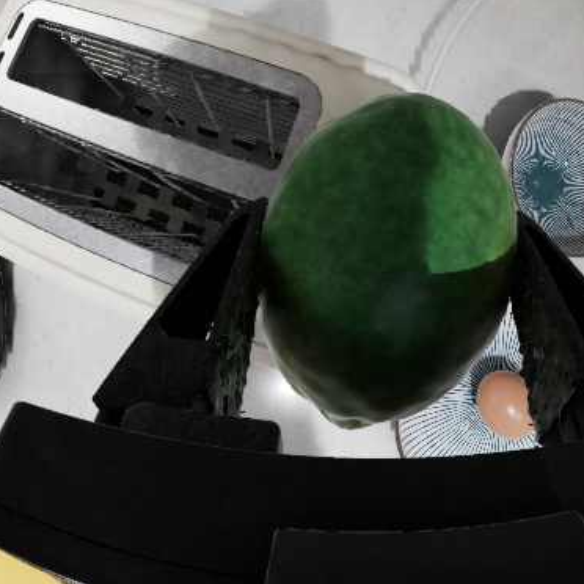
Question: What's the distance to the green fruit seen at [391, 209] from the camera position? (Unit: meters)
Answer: I'd say 0.080 m.

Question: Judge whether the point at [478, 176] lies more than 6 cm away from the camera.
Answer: yes

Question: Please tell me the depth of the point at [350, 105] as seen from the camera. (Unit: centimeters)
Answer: It's 15.7 cm away.

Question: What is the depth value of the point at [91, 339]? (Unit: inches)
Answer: Its depth is about 12.8 in.

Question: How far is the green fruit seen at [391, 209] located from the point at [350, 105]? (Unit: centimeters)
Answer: Straight line: 9.4 cm.

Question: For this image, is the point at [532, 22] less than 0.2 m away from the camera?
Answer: no

